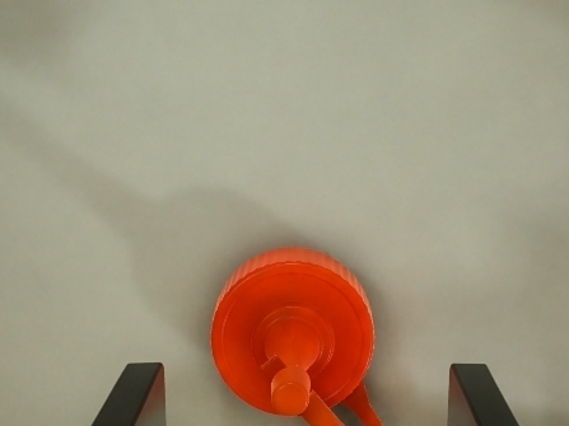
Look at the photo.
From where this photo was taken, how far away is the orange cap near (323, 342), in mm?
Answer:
211 mm
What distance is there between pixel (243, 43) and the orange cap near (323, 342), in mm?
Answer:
77 mm
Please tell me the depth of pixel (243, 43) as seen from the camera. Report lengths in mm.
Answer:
217 mm
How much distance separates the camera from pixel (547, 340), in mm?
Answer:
229 mm
